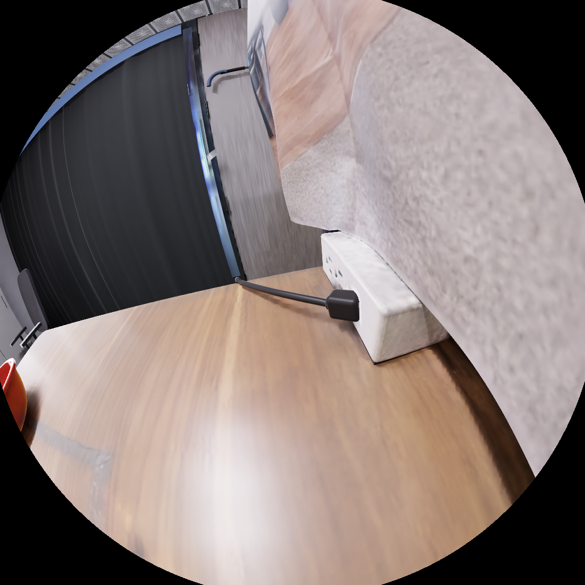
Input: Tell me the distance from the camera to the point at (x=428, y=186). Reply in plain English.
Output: It's about 2.8 inches away.
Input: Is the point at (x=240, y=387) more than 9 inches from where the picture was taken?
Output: no
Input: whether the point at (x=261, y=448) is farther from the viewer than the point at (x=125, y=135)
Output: no
